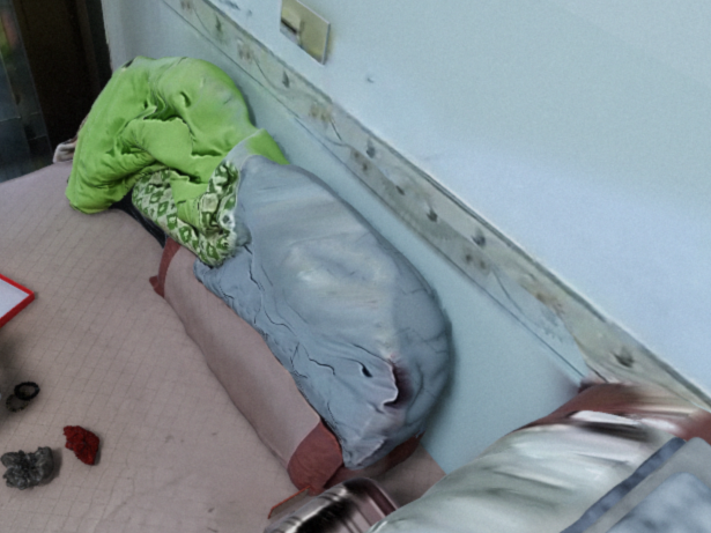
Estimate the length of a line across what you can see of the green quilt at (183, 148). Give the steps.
Physical span: about 42.7 cm
Endpoints: (153, 222), (217, 67)
Span in pixels = sqrt((217 - 153)^2 + (222 - 67)^2) = 168 px
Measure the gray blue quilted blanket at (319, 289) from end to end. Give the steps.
Physical span: about 63.7 cm
Endpoints: (238, 188), (426, 423)
Span in pixels = sqrt((426 - 238)^2 + (423 - 188)^2) = 301 px
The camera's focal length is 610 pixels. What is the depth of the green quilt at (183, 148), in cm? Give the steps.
Depth = focal length * physical span / span in pixels = 610 * 42.7 / 168 = 155.0 cm
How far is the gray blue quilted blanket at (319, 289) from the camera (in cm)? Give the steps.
Depth = focal length * physical span / span in pixels = 610 * 63.7 / 301 = 129.1 cm
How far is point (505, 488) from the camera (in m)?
0.787
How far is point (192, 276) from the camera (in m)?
1.583
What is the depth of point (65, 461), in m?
1.383
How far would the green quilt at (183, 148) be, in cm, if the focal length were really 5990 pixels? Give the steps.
Depth = focal length * physical span / span in pixels = 5990 * 42.7 / 168 = 1522.5 cm
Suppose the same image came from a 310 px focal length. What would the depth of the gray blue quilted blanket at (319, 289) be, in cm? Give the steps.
Depth = focal length * physical span / span in pixels = 310 * 63.7 / 301 = 65.6 cm
